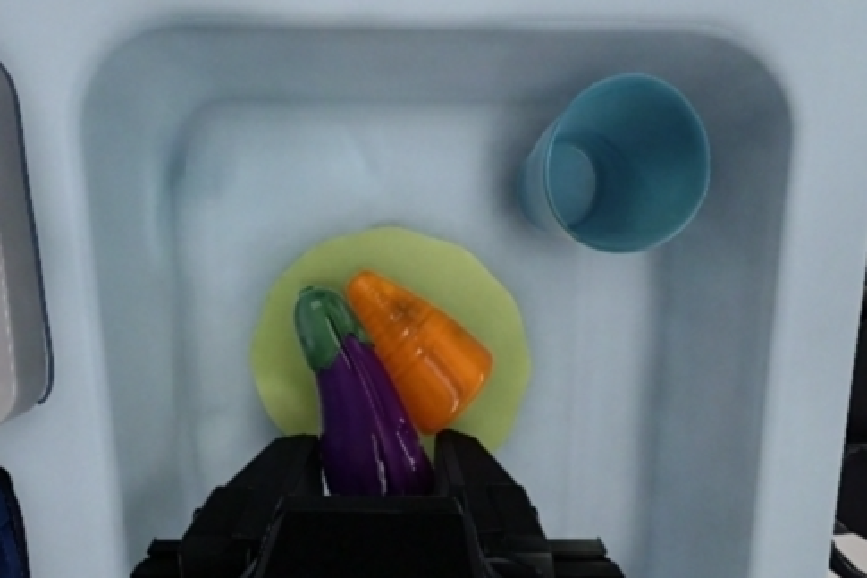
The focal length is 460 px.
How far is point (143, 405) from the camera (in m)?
0.117
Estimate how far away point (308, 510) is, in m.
0.066
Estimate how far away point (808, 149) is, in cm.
10.1
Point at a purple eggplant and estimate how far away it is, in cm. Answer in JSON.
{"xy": [338, 351], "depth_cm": 11.9}
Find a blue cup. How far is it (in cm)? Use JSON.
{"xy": [656, 181], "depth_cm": 11.8}
